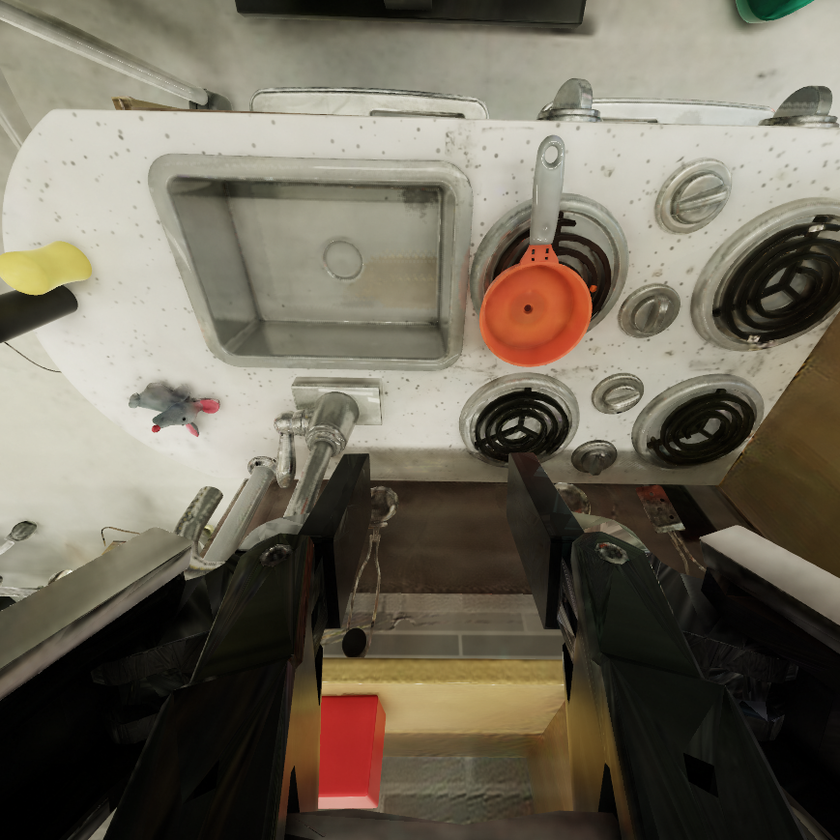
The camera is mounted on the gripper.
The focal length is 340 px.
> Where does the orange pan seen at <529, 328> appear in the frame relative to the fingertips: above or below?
above
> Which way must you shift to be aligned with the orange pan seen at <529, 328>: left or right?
right
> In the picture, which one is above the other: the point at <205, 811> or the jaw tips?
the jaw tips
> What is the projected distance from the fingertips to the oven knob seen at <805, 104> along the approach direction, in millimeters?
217
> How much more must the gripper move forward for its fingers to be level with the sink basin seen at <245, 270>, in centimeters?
28.4
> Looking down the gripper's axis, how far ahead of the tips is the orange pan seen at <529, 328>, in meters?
0.210
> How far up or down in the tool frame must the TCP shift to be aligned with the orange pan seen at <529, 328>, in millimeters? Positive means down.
-28
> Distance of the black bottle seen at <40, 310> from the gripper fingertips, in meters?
0.385
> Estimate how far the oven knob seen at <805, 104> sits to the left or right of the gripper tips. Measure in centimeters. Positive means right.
29.8
